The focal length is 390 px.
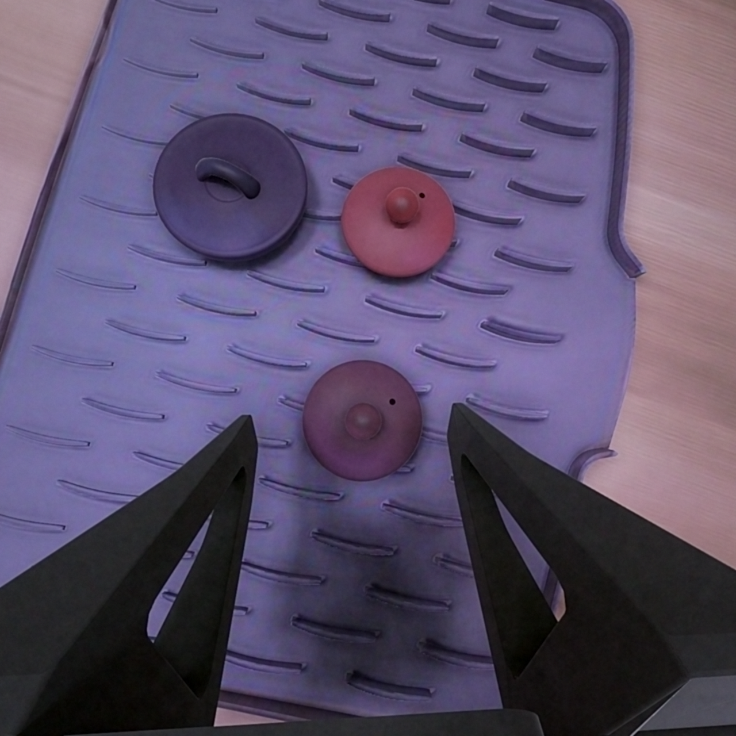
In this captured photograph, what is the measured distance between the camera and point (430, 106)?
0.173 meters

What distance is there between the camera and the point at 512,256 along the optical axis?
16.3cm

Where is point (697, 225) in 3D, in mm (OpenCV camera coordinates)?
(147, -64, 173)

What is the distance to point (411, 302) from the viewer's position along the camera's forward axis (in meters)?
0.163

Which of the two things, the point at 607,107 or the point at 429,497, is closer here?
the point at 429,497

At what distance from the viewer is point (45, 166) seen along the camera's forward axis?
0.168 meters

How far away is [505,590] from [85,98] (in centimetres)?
23.7

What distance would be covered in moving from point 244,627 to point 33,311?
0.150 metres

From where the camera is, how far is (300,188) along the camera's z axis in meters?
0.150

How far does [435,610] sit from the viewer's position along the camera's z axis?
0.147m

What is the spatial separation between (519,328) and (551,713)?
0.423 feet

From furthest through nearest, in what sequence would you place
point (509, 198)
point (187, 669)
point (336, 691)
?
point (509, 198) → point (336, 691) → point (187, 669)

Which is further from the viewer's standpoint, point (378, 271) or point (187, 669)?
point (378, 271)

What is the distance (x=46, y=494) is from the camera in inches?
5.85

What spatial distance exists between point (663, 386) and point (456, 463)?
11.7 centimetres

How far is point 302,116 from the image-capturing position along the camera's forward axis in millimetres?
169

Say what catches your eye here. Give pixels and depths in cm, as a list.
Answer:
- dark purple teapot lid (206, 191): 14.7 cm
- red teapot lid (380, 217): 14.9 cm
- purplish maroon teapot lid (378, 413): 13.3 cm

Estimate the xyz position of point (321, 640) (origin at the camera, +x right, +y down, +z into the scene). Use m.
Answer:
(-0.018, 0.105, 0.149)
